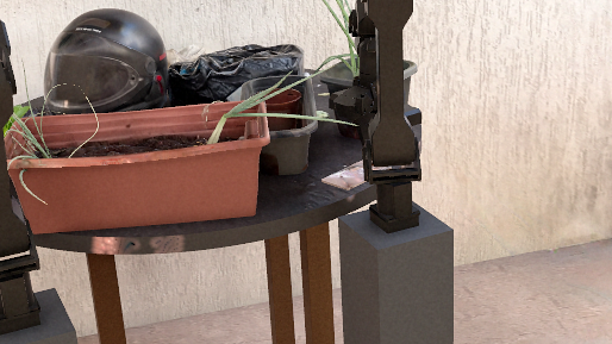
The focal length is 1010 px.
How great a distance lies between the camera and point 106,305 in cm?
196.1

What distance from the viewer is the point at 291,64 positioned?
2.23m

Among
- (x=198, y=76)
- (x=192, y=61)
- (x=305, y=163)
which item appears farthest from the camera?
(x=192, y=61)

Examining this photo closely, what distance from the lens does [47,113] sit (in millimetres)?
2164

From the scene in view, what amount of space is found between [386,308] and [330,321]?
472 millimetres

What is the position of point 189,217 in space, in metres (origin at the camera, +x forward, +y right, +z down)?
(1.715, -0.196, 0.077)

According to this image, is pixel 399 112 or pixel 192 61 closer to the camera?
pixel 399 112

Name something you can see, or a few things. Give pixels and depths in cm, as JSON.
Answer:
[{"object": "green onion seedling", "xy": [231, 112], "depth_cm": 163.9}, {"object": "long terracotta planter", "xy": [169, 177], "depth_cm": 167.2}]

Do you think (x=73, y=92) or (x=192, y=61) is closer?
(x=73, y=92)

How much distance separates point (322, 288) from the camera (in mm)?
2064

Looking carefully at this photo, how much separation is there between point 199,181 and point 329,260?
17.98 inches

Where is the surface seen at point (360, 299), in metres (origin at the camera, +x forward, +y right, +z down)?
(1.700, 0.091, 0.213)

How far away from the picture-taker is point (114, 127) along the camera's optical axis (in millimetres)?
1807

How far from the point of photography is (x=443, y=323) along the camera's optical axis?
67.14 inches

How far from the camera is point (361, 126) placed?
6.137 feet

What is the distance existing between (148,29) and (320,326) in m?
0.73

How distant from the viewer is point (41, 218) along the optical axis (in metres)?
1.69

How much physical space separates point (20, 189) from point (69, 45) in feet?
1.65
